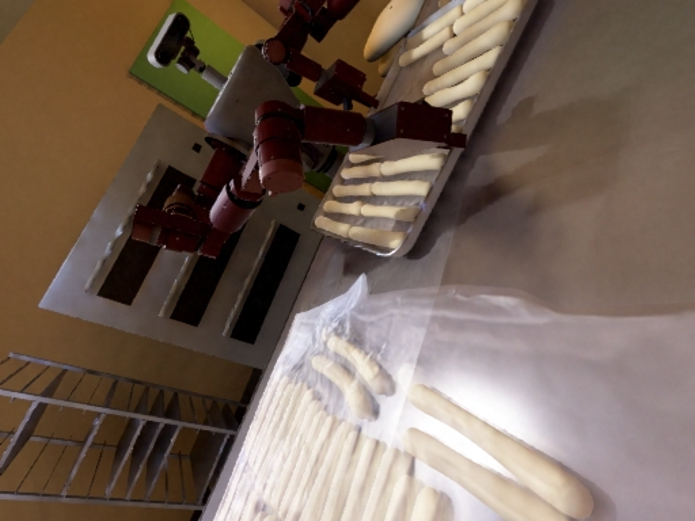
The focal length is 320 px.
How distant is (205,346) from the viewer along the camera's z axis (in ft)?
6.622

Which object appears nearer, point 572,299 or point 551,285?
point 572,299

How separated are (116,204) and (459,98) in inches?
75.67

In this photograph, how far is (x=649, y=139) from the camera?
326 mm

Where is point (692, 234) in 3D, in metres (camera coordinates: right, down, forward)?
(0.289, -0.022, 0.267)

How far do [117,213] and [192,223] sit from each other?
1.551 meters

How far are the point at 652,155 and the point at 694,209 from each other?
2.98 inches

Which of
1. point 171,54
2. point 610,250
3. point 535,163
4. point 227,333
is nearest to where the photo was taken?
point 610,250

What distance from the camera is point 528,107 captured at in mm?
482

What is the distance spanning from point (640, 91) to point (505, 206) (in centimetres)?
17.8

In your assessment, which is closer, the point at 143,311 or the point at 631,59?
the point at 631,59

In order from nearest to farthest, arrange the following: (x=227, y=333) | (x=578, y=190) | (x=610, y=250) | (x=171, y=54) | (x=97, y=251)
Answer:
(x=610, y=250) < (x=578, y=190) < (x=171, y=54) < (x=97, y=251) < (x=227, y=333)

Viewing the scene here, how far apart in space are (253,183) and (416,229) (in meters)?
0.270

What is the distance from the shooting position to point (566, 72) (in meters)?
0.451

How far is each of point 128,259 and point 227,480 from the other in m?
1.516

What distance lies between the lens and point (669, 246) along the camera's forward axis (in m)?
0.276

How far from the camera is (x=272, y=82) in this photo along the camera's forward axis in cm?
97.3

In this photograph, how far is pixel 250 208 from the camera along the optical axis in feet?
1.662

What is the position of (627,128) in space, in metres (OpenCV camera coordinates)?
(0.306, -0.144, 0.348)

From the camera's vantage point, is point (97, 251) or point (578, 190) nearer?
point (578, 190)

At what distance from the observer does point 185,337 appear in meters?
1.961

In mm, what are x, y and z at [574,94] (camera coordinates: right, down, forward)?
(302, -221, 424)

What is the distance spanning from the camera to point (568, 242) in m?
0.348
